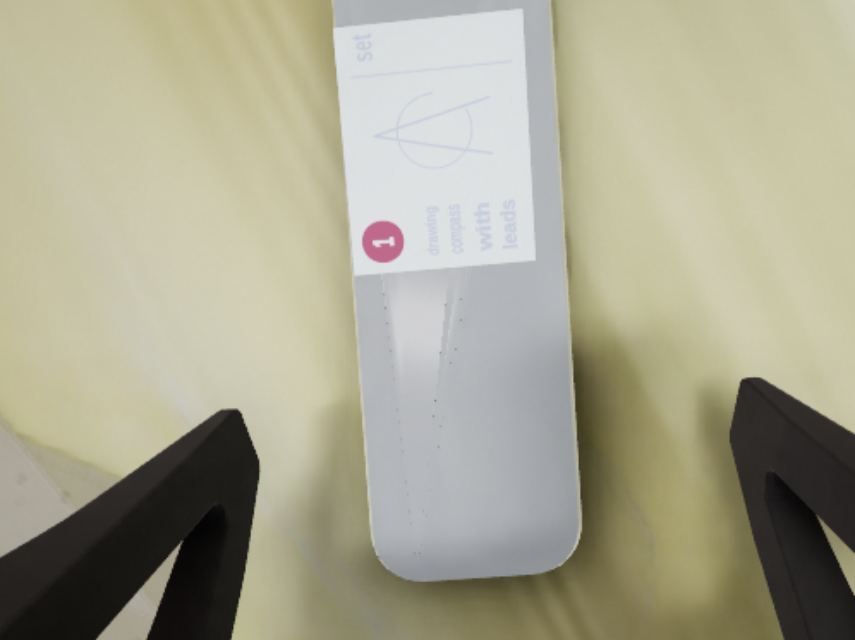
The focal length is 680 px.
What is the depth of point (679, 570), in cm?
15.4
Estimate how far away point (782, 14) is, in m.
0.15
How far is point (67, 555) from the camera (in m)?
0.07
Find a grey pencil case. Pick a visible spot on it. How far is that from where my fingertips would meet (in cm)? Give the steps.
Where the fingertips would meet: at (492, 421), depth ≈ 11.1 cm
Grey pencil case: at (491, 323), depth ≈ 13.4 cm
Forward = object depth − fingertip depth = 13.4 − 11.1 = 2.3 cm
Right of the fingertips ≈ 0.0 cm
Down from the fingertips ≈ -1.6 cm
Distance = √(forward² + right² + down²) = √(2.3² + 0.0² + (-1.6)²) = 2.8 cm
